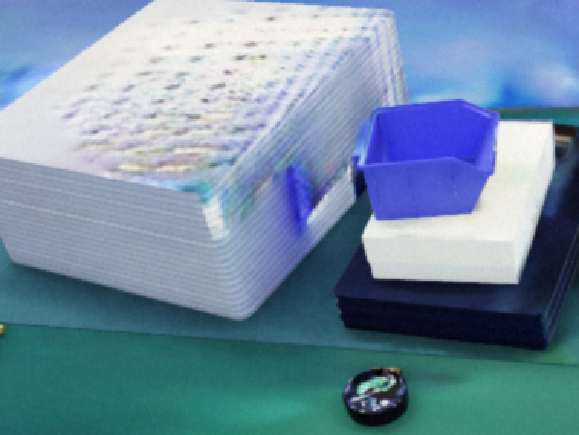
the blue bin located at column 416, row 176 further than 21 inches from cam
Reply YES or NO.
YES
Let me know whether the white box located at column 518, row 205 is farther from the camera than 100 inches. Reply YES or NO.
NO
What is the depth value of the black trays located at column 492, row 322? Measure in inches.
38.6 inches
Which one is farther, camera-wise: the point at column 126, row 171 or the point at column 546, row 417?
the point at column 126, row 171
Give me the depth of the point at column 173, row 214. Measure in inches.
41.8 inches
What is the depth value of the point at column 394, row 40? Measure in inches.
49.2 inches
camera to the point at column 521, row 273 distance pls
Measure in inches.
39.4 inches
So how far is the black trays located at column 492, row 322 from the point at column 156, row 364? Measure in inches.
13.1 inches
